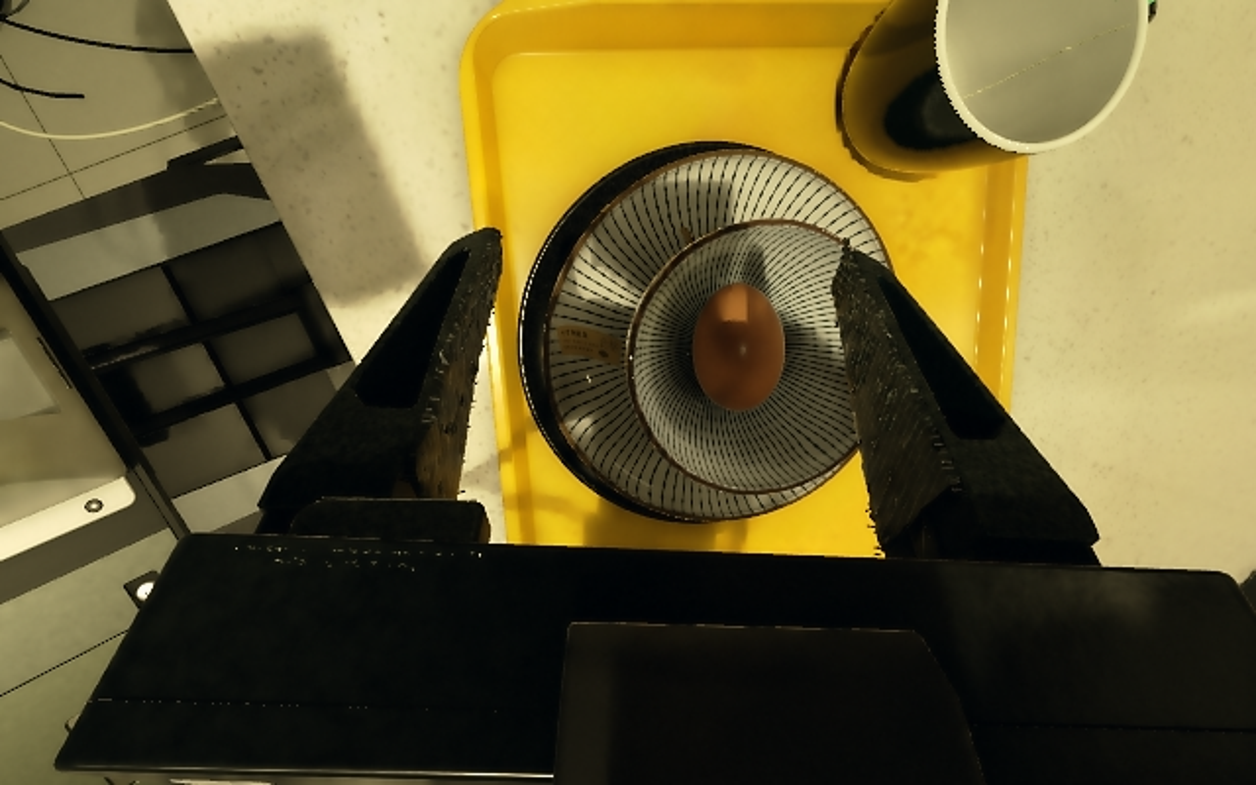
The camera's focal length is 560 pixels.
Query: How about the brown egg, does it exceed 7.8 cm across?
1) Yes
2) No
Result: 2
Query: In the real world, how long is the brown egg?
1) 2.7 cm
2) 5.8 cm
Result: 2
